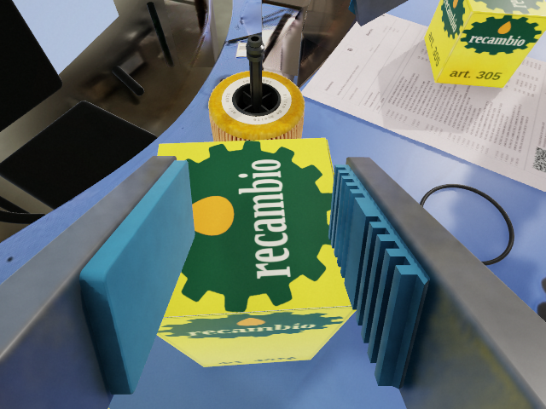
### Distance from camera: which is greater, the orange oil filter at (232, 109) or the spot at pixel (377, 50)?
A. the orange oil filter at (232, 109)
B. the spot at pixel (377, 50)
B

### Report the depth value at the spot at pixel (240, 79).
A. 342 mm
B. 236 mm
B

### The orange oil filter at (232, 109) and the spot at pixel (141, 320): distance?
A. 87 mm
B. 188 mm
B

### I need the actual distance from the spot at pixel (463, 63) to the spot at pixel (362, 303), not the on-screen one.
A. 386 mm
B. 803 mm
A

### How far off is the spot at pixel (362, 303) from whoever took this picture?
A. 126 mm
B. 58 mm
B

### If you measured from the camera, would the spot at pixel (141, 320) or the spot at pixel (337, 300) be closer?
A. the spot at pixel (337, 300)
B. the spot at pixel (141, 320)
B

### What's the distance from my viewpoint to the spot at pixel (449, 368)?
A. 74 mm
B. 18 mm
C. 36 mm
C

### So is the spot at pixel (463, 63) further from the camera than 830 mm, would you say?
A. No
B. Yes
A

